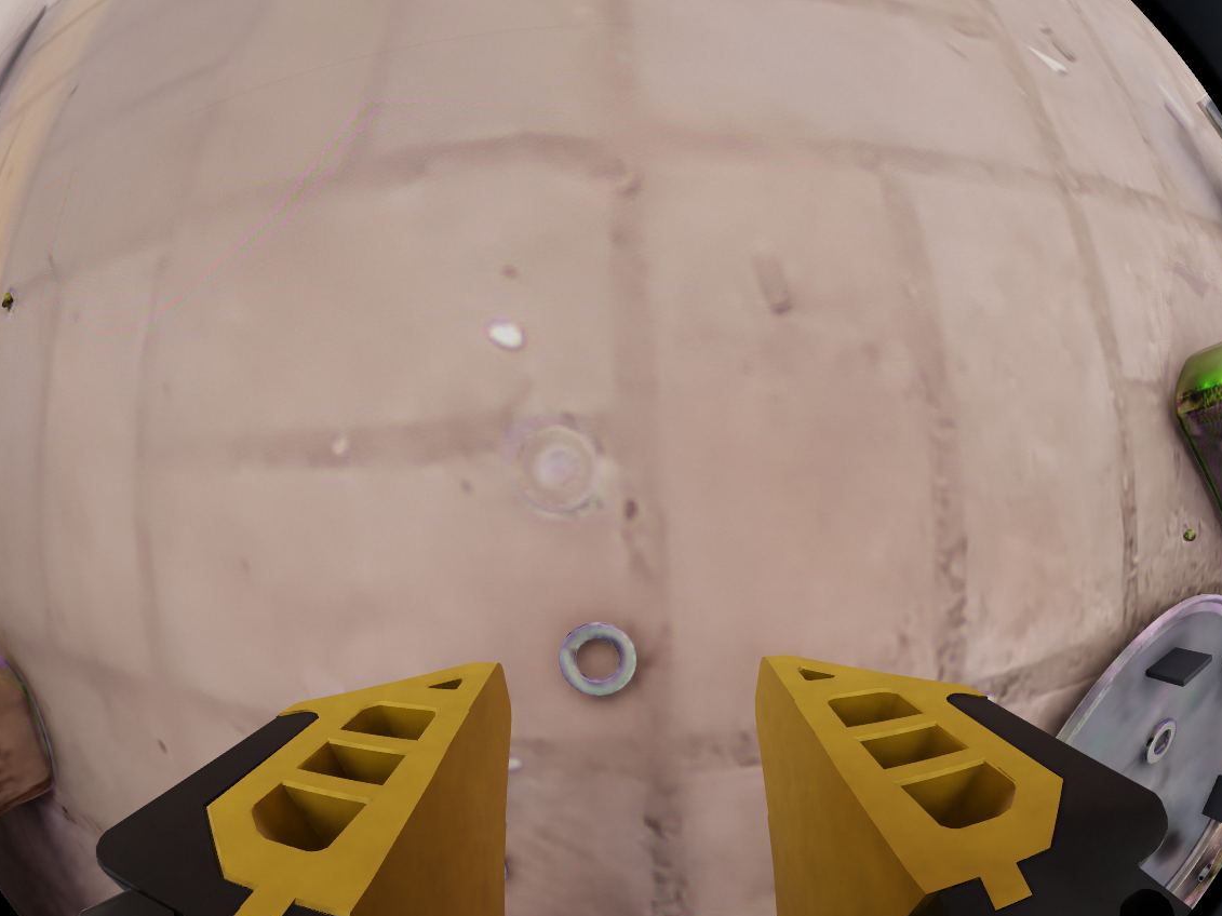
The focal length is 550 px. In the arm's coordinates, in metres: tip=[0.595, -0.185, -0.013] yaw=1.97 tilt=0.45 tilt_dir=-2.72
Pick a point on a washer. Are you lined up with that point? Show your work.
Washer: at (626, 668)
Going straight down, the gripper lands at: (632, 606)
Offset right in the picture ≈ -0.002 m
Offset up in the picture ≈ -0.018 m
Picture right, in the arm's axes = (cos(yaw), sin(yaw)) = (cos(1.97), sin(1.97)) = (-0.389, 0.921)
Picture up, in the arm's axes = (-sin(yaw), cos(yaw)) = (-0.921, -0.389)
Move = offset right × picture right + offset up × picture up = -0.002 × (-0.389, 0.921) + (-0.018) × (-0.921, -0.389) = (0.017, 0.005) m
Target = tip + move = (0.595, -0.185) + (0.017, 0.005) = (0.612, -0.180) m
Length of the move = √(0.017² + 0.005²) = 0.018 m
Lined up (within 0.02 m)? 0.018 < 0.02, so yes
